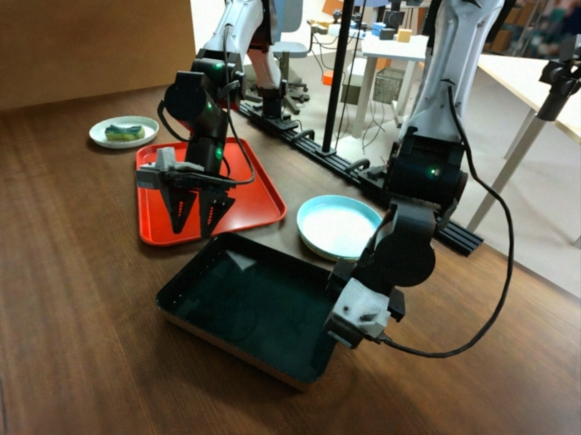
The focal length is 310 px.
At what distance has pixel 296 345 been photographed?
45.5cm

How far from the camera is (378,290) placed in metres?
0.388

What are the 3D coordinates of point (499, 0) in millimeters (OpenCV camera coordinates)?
(227, -235, 341)

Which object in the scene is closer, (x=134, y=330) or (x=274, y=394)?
(x=274, y=394)

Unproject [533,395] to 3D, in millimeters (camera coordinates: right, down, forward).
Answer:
(333, 244, 431)

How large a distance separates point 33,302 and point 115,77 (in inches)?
38.50

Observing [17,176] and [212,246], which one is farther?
[17,176]

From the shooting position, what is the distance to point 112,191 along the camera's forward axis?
725 mm

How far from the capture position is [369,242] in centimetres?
39.6

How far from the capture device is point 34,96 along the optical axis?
1059mm

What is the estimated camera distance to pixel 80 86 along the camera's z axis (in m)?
1.124

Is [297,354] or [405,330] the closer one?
[297,354]

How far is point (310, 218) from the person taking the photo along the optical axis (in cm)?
67.0

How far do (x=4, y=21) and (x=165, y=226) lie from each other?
0.875 m

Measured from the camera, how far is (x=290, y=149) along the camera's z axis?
93.4 cm

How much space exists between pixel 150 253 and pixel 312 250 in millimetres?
306

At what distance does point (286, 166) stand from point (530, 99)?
135.9cm
